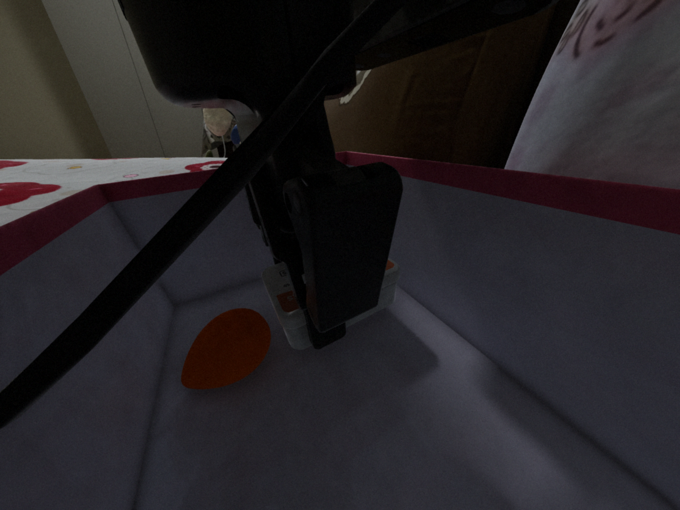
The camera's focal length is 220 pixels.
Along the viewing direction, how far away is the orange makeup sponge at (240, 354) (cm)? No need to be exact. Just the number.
12

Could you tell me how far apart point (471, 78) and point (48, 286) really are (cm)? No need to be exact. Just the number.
28

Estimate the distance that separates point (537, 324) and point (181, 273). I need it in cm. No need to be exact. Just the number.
25

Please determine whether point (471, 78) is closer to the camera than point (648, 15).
No

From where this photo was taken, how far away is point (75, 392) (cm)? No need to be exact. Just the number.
9

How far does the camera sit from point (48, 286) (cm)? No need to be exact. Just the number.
9

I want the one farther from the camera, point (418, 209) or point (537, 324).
point (418, 209)

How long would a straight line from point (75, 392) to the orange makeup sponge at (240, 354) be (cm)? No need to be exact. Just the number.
6

